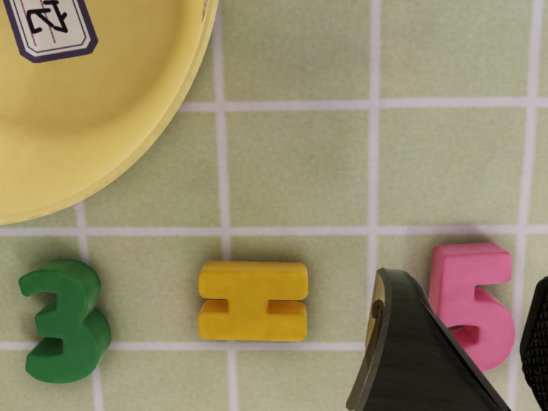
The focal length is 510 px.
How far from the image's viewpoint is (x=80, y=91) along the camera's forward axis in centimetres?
15.6

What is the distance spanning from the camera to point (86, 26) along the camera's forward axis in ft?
0.498

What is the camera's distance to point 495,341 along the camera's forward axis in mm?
155

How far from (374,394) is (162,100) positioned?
0.106 m

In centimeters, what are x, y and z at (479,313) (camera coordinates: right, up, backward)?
(6.2, -3.2, -15.4)

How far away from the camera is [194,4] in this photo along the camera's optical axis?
142mm

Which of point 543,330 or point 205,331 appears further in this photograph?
point 205,331

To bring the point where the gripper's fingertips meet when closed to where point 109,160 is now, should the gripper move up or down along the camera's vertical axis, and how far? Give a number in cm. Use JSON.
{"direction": "up", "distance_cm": 3.4}

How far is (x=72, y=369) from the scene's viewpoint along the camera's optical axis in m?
0.161

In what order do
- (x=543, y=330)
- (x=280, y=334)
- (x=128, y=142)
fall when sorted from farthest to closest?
(x=280, y=334) > (x=128, y=142) > (x=543, y=330)

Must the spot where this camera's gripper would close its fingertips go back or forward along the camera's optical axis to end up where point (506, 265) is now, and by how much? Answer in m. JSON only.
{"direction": "forward", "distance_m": 0.041}

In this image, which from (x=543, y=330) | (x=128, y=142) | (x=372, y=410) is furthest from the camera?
(x=128, y=142)

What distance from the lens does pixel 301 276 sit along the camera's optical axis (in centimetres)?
15.5

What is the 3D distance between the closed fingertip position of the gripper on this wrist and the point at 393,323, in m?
0.038

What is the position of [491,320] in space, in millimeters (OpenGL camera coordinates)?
(65, -34, -154)

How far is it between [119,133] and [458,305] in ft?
0.368

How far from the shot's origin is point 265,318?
15.8 cm

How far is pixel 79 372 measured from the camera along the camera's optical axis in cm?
16.1

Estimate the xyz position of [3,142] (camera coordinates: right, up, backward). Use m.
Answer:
(-0.081, 0.019, -0.153)

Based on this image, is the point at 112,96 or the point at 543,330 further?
the point at 112,96

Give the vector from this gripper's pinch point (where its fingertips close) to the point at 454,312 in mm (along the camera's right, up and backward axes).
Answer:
(13, -10, -44)

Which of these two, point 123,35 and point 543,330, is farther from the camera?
point 123,35

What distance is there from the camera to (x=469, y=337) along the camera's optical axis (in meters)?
0.160

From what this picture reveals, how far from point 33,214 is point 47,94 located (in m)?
0.057

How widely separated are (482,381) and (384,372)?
12mm

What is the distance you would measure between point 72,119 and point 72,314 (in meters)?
0.060
